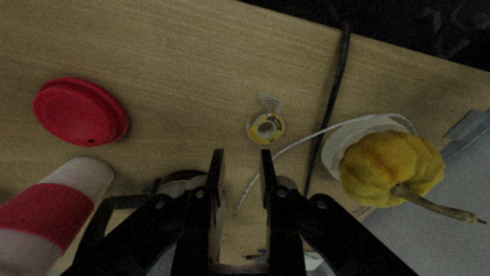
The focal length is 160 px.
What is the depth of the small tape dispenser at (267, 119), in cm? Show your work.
Real size ≈ 7.3 cm
Opposite edges: (258, 143), (277, 97)
Size in the image = √((277 - 258)² + (143 - 97)²) = 50 px
Depth = focal length × real size / size in the image = 160 × 7.3 / 50 = 23.4 cm
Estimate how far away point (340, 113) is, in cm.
25.1
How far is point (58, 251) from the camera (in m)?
0.184
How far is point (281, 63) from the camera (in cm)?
20.2
